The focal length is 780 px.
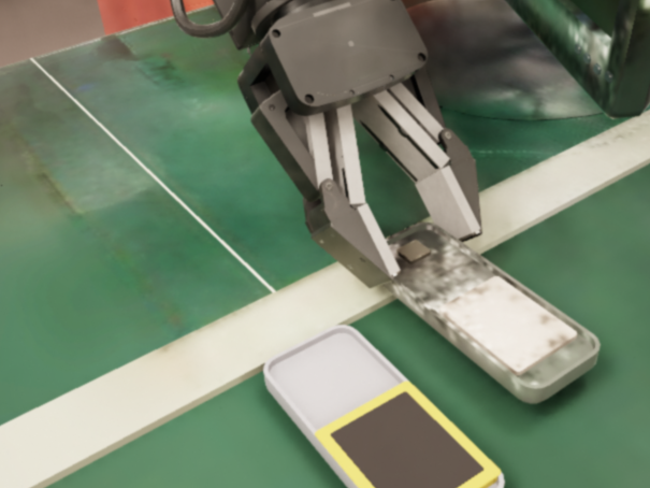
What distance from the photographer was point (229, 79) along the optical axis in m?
0.623

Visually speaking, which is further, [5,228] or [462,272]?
[5,228]

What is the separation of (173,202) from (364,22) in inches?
6.98

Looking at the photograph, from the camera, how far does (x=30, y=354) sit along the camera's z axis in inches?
15.28

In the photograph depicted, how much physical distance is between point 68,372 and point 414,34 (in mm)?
238

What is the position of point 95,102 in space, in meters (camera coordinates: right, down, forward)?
(-0.178, -0.109, 0.603)

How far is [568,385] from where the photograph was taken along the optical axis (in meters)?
0.353

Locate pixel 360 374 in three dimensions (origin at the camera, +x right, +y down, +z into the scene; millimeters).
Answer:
(16, 59, 353)

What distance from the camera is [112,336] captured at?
395mm

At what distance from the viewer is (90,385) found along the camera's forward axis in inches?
14.31

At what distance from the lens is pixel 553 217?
17.88 inches

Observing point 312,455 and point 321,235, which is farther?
point 321,235

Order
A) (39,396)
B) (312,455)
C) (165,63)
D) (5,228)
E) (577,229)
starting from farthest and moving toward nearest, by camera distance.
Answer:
(165,63) → (5,228) → (577,229) → (39,396) → (312,455)

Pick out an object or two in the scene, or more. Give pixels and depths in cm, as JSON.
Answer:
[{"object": "yellow framed handset", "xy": [340, 369], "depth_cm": 35.6}]

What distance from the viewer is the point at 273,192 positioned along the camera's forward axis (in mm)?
490

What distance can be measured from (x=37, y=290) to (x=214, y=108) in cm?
21.7

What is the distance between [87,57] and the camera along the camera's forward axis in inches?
26.45

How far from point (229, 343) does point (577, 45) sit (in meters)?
0.238
